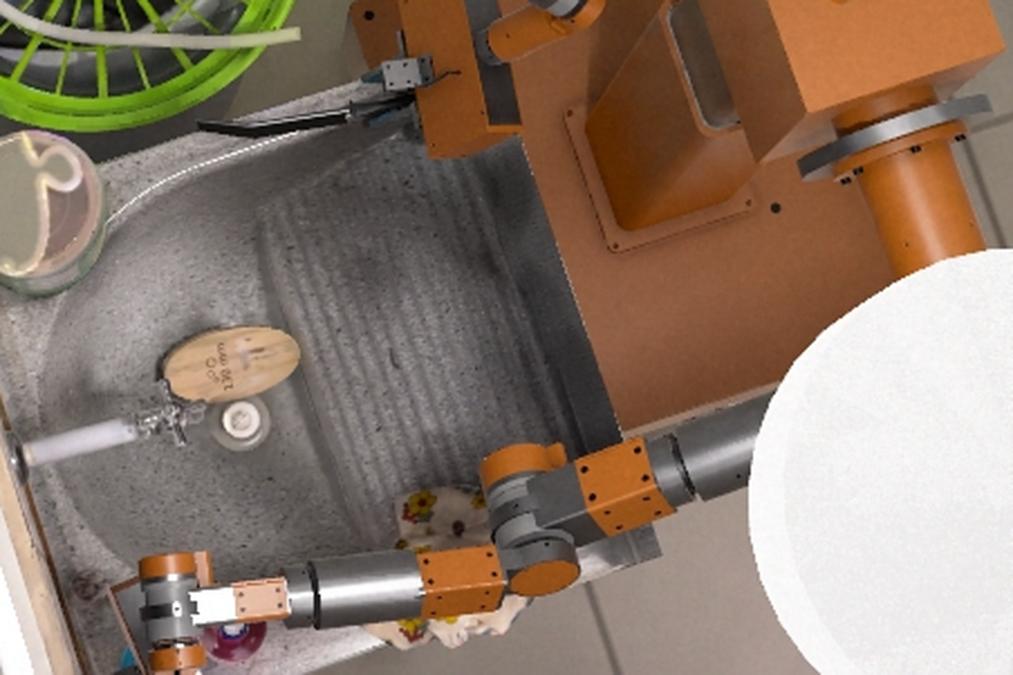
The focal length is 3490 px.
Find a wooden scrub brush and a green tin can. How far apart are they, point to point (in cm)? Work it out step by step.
Wooden scrub brush: pixel (254, 366), depth ≈ 339.1 cm
Green tin can: pixel (23, 229), depth ≈ 312.2 cm
Gap across the image ≈ 24.7 cm
Depth gap = 339.1 - 312.2 = 26.9 cm
Total distance = √(gap across the image² + depth gap²) = √(24.7² + 26.9²) = 36.5 cm
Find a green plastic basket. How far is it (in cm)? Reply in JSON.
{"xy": [263, 16], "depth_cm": 356.4}
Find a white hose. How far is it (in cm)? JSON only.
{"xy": [285, 37], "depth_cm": 348.1}
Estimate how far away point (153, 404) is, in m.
3.406
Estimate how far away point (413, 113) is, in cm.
320.5
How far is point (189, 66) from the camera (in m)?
3.575
